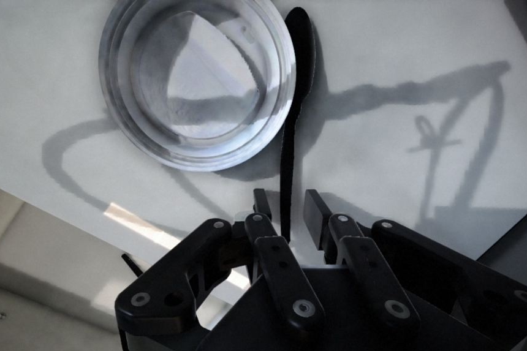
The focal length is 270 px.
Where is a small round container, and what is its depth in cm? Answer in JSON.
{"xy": [216, 84], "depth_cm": 14.6}
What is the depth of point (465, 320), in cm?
8.5
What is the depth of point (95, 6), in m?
0.13
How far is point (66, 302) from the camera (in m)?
0.35
